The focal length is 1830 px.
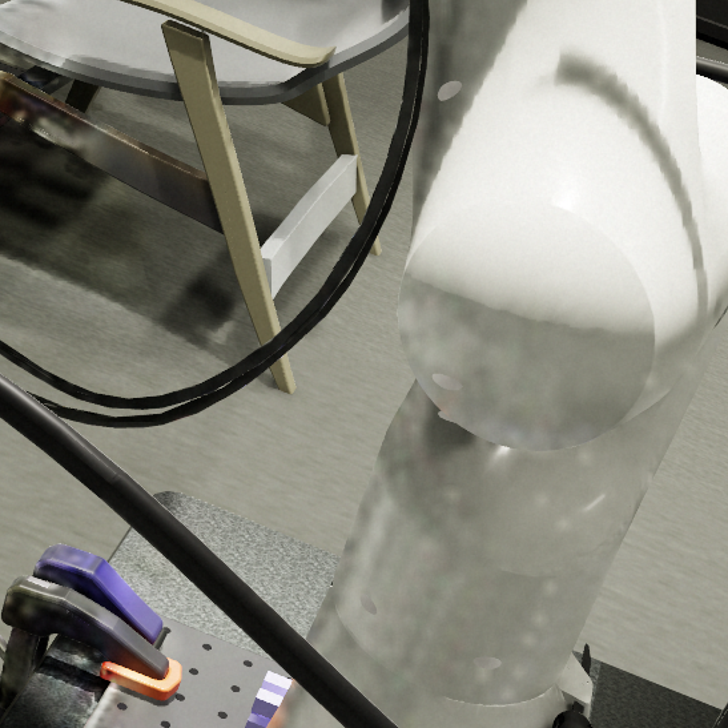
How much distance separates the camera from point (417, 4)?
64.4cm

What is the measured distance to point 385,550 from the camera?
2.504ft

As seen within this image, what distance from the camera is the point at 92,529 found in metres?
2.57

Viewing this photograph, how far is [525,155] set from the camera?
630mm

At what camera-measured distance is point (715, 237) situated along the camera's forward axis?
66.7 cm

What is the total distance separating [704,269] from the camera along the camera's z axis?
651 mm

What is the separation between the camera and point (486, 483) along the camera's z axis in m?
0.74

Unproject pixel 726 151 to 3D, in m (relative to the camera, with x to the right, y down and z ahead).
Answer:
(0.141, -0.083, 0.718)

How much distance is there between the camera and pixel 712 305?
663 mm

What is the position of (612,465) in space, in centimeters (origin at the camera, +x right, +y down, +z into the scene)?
(10.3, 4.2, 76.2)

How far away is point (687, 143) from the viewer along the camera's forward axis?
0.65m
